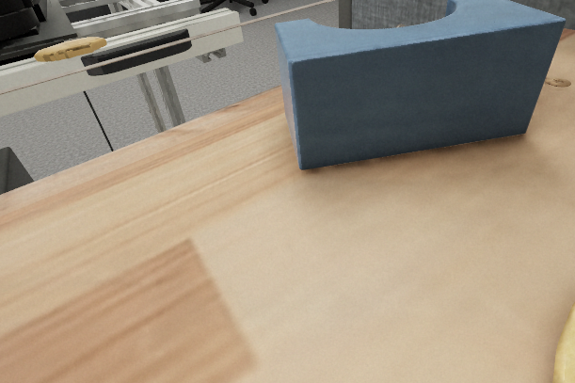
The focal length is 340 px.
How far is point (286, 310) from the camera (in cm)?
5.9
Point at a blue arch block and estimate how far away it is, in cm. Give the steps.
Pixel: (501, 79)
Opposite edges: (283, 97), (553, 57)
Apparent size = sqrt((553 - 283)^2 + (97 - 57)^2) = 273 px
True size ≈ 6.2 cm
Depth = focal length * true size / apparent size = 340 * 6.2 / 273 = 7.7 cm
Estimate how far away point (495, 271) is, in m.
0.060
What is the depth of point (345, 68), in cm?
7.3
